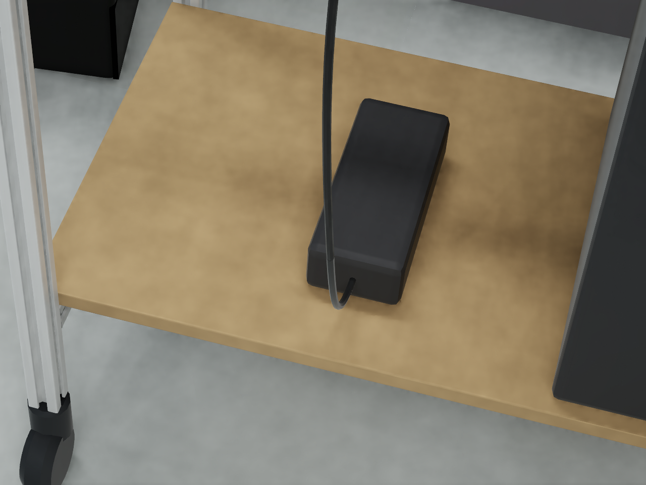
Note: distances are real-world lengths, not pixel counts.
the point at x=396, y=195 to the point at x=575, y=190 dist: 5 inches
the point at x=622, y=277 distance from the point at x=180, y=133: 14 inches
depth of the point at x=42, y=168: 36 inches
the point at x=180, y=133/the point at x=622, y=277 closer to camera: the point at x=622, y=277
more remote of the point at x=575, y=190 and the point at x=370, y=16: the point at x=370, y=16
the point at x=396, y=195 depth value: 40 inches
the point at x=122, y=426 depth value: 45 inches
